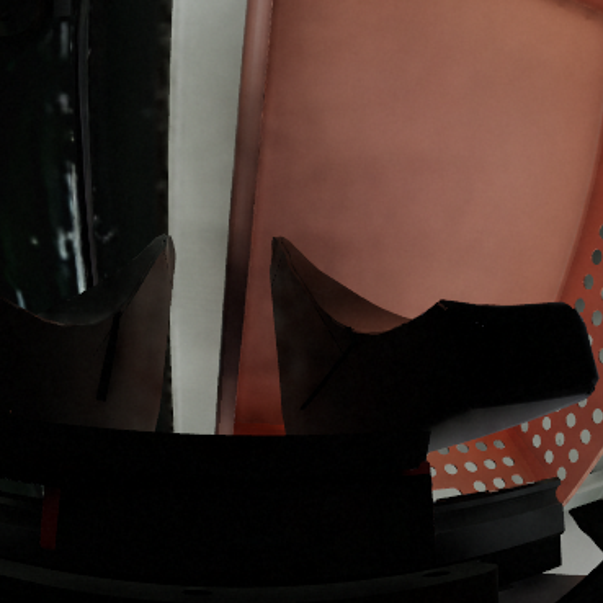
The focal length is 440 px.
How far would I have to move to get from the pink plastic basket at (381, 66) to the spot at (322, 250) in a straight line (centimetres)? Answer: 9.2
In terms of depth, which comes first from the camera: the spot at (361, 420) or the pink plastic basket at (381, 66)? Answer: spot at (361, 420)
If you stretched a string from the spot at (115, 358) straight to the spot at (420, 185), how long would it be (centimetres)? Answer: 17.1
